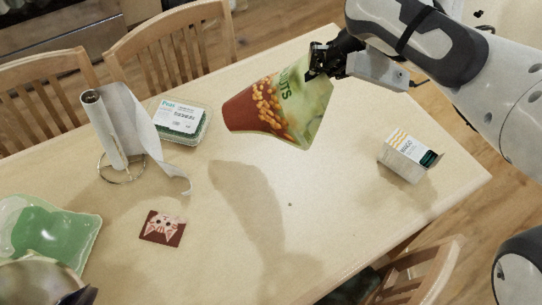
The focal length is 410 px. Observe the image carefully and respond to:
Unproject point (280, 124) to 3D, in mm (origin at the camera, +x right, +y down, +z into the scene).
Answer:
(21, -61, 915)

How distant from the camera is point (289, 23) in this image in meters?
2.62

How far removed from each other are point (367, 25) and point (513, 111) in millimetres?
226

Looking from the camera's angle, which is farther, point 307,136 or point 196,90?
point 196,90

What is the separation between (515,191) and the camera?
2.06 m

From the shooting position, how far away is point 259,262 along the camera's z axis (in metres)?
1.01

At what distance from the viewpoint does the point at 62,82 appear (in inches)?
88.03

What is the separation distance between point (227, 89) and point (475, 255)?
136.4cm

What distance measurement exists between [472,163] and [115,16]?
1849 millimetres

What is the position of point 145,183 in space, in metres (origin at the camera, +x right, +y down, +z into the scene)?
(-0.335, 0.082, 1.107)

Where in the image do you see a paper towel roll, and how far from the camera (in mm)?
(128,113), 1004 mm

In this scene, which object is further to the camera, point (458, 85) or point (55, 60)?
point (55, 60)

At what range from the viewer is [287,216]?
1084 millimetres

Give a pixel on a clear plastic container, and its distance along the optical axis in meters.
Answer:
(172, 115), 1.171 meters

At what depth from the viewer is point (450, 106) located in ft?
7.66

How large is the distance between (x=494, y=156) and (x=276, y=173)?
60.59 inches

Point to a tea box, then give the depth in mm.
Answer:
(400,160), 1131 mm

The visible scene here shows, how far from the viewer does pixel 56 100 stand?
7.116ft

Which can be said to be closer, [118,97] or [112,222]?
[118,97]

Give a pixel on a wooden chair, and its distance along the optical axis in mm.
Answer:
(136, 41), 1266 mm

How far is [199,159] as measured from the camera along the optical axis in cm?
115.8
